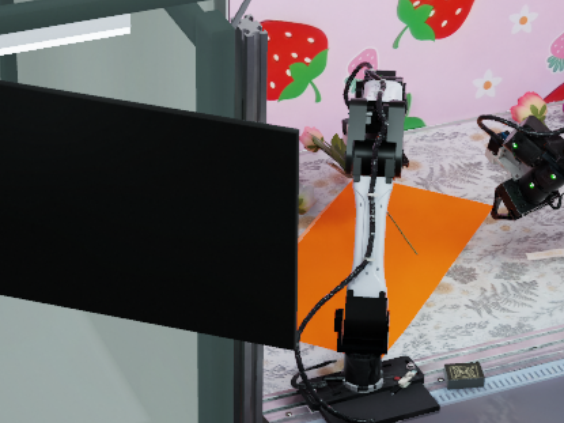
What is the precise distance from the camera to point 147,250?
2.982 meters

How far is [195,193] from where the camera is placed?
9.550ft

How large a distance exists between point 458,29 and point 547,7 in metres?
0.196

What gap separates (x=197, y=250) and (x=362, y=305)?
70.7 cm

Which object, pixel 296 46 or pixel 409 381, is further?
pixel 296 46

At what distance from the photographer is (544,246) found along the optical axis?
4.078m

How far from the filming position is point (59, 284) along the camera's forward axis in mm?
3059

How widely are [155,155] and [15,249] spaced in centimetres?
27.7

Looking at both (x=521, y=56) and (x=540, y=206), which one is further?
(x=521, y=56)

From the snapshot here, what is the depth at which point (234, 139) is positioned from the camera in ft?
9.347

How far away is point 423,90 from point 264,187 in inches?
63.78

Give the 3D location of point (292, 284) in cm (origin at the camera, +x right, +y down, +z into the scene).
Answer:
(1.4, 9.5, 293.2)

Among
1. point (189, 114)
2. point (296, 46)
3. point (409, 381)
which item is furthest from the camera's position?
point (296, 46)

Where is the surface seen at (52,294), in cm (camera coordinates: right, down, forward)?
(-31.1, 11.2, 307.1)

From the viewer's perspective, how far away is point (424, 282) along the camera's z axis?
156.30 inches

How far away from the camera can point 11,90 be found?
2.924 metres

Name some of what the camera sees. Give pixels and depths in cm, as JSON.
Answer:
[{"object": "rose stem", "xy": [310, 136], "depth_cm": 420.1}, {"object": "small black box", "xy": [464, 377], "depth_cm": 368.1}]

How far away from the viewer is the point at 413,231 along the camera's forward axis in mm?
4113
